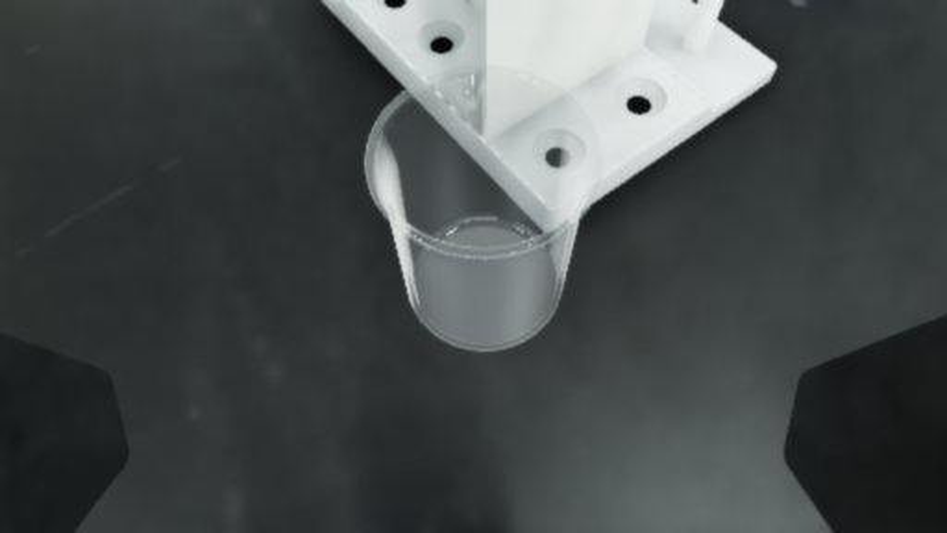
forward distance from the gripper tips along the gripper's axis to the clear glass beaker: 5.0 cm.
left or right from the jaws to the spot at [41, 4]: Left.
up-down alignment to the spot at [41, 4], tool frame: Up by 4.3 cm.
horizontal and vertical fingertip correction for the spot at [727, 458]: Right by 6.5 cm, then down by 6.2 cm.
the spot at [191, 263] left/right from fingers: Left by 8.0 cm.
the spot at [191, 263] offset from the fingertips along pointing direction: 11.4 cm.
axial distance tip to the spot at [41, 4]: 19.9 cm.
